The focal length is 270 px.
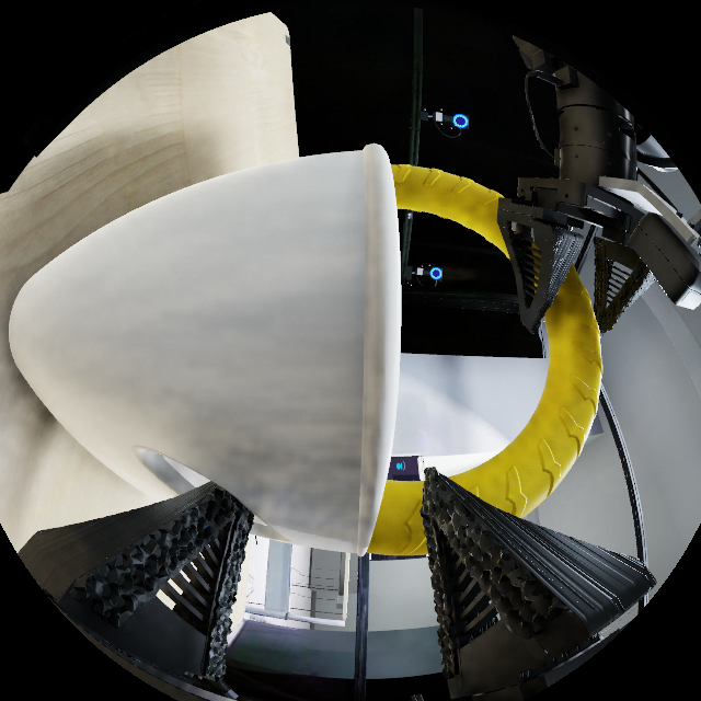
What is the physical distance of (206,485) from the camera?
0.063 metres

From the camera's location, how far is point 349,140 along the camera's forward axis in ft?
3.524

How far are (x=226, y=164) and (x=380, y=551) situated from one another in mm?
341

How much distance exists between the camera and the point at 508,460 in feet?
0.369

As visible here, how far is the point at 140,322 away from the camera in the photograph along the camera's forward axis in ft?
0.098

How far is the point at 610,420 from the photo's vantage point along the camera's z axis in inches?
35.84

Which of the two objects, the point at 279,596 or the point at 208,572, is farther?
the point at 279,596

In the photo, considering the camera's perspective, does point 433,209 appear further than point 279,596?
No

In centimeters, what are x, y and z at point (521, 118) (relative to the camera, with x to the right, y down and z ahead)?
(100.4, -135.6, 92.2)

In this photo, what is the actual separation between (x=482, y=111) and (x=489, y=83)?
0.187 metres

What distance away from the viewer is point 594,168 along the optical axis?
0.082 m

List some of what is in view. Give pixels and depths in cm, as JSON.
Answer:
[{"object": "white plastic basket", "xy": [289, 406], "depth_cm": 3.0}]

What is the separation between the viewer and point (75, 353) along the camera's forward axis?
0.033 meters

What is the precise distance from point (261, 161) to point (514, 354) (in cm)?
189.3

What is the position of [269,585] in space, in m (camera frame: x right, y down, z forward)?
(-0.451, 1.318, 1.054)

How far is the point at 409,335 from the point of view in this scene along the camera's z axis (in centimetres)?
168.8

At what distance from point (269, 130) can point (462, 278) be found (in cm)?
160.4

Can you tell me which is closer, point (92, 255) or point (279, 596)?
point (92, 255)
